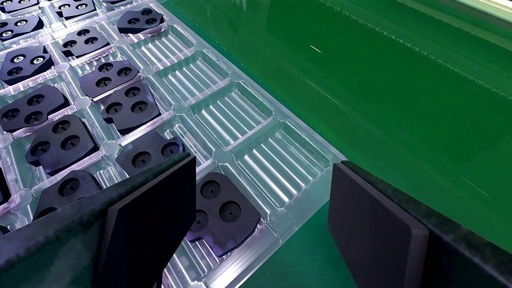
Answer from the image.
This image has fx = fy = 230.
the black block near (x=136, y=26) left/right of gripper: left
wrist image vertical delta from the gripper axis to the black block near (x=136, y=26): up: 120 mm
end effector tip to the spot at (x=135, y=145) distance: 113 mm
